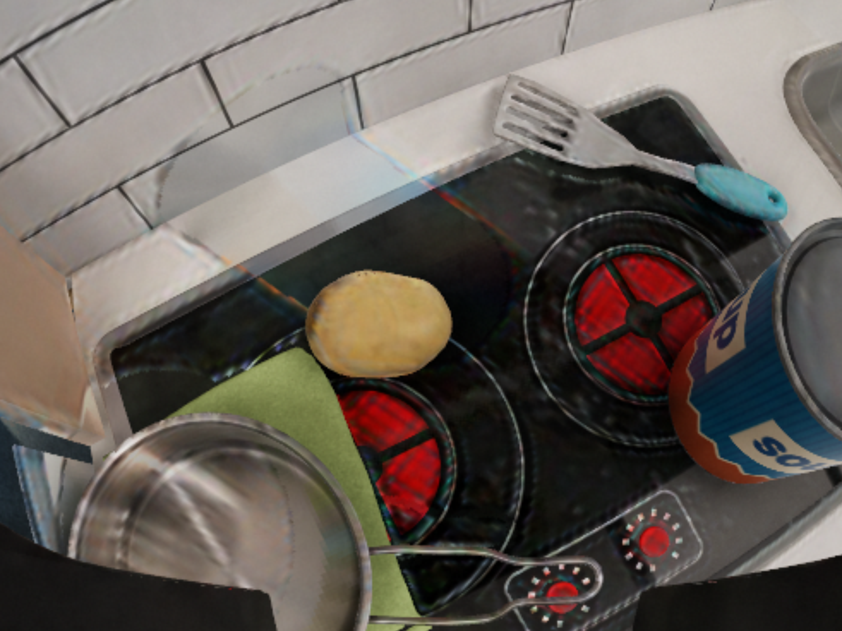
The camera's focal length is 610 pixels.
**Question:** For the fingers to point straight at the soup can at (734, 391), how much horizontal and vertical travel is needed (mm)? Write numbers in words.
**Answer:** seventy-nine millimetres to the right, twenty-one millimetres up

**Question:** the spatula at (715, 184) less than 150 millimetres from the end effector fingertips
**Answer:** no

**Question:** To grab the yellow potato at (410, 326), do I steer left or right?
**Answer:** left

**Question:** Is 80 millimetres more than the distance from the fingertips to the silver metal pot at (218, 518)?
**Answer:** no

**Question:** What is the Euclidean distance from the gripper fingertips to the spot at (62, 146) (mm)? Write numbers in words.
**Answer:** one hundred eighty-eight millimetres

